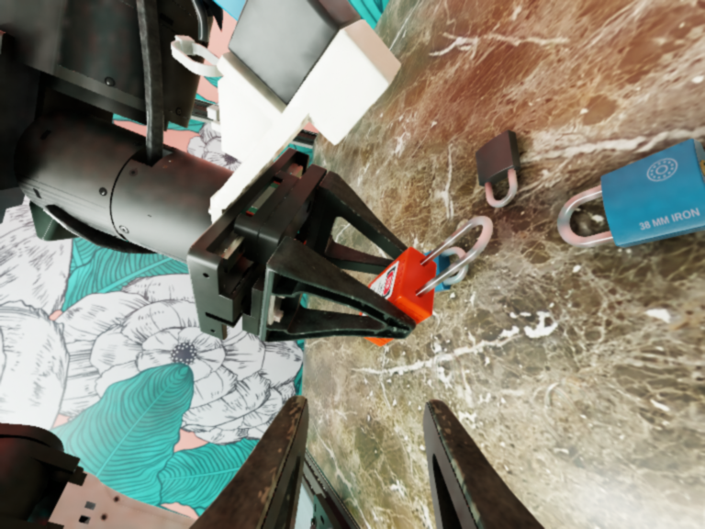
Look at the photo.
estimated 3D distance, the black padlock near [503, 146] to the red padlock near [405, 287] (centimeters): 13.7
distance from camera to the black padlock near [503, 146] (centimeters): 20.9
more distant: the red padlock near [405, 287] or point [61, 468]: point [61, 468]
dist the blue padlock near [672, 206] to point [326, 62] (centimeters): 15.0
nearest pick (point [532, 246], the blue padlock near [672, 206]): blue padlock near [672, 206]
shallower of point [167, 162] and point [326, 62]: point [326, 62]
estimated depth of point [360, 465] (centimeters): 38.3
